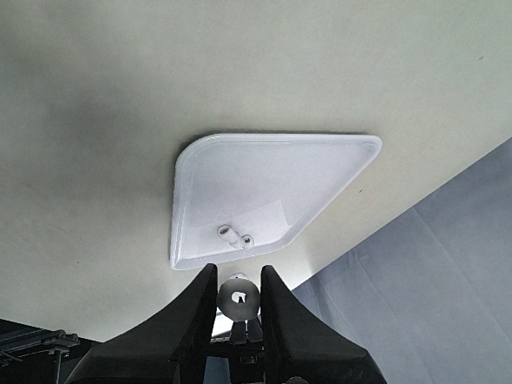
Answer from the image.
Tell me the sideways distance I'd have to cover to line up with the white tray at <276, 168>. [millimeters] Digits only. Positive means left. Answer: -30
how far up or down should you move the gripper, in its own frame, to line up on the white tray at <276, 168> (millimeters)? Digits only. Count up as positive. Answer: 37
Advance the TCP 300 mm along its approach direction: would it remain short of the white tray at <276, 168>? Answer: no
